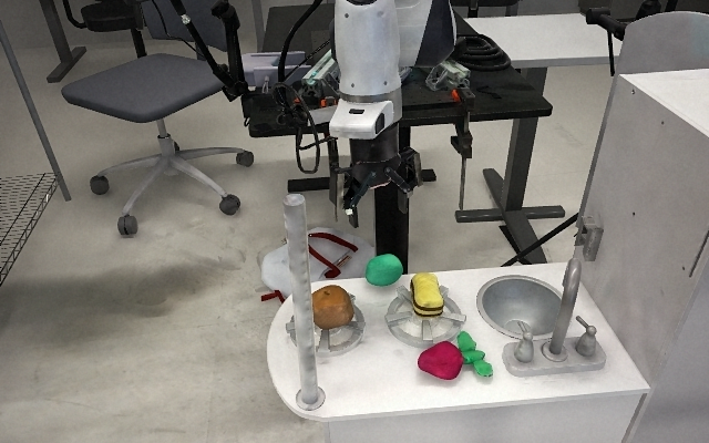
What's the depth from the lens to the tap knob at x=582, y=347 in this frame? Depth: 82.3 centimeters.
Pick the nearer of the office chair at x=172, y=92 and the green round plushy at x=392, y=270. That's the green round plushy.
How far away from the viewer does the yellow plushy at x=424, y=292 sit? I'd say 88.4 centimeters.
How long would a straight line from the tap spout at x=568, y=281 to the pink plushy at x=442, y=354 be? Just about 21.6 centimeters.
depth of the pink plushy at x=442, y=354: About 80.6 centimeters from the camera.
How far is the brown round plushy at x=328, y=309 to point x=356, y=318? Best guess: 9.0 centimeters.
